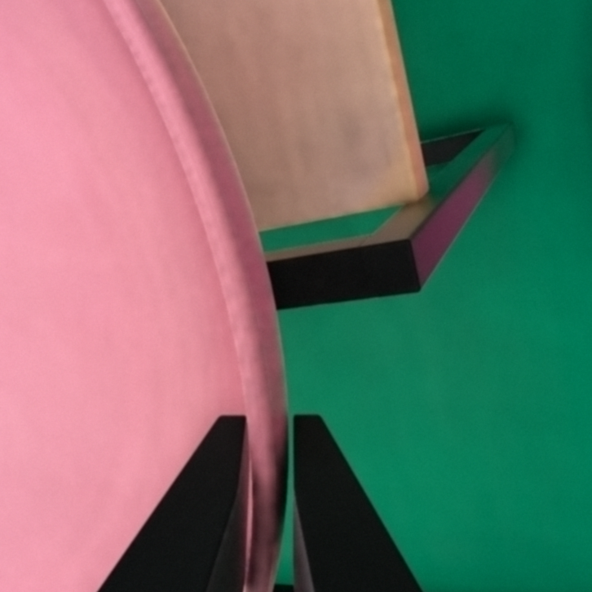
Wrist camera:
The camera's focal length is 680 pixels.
is point column 155, row 359 nearer to camera compared to point column 2, row 509
(Y/N)
Y.
Looking at this photo, what's the depth of point column 189, row 59?
2.9 inches.
Estimate the camera's range to point column 543, row 173.
10.7 inches.
I'd like the distance from the camera to point column 186, row 468.
2.9 inches.
In this picture, how far from the camera is point column 254, row 420?
2.9 inches.
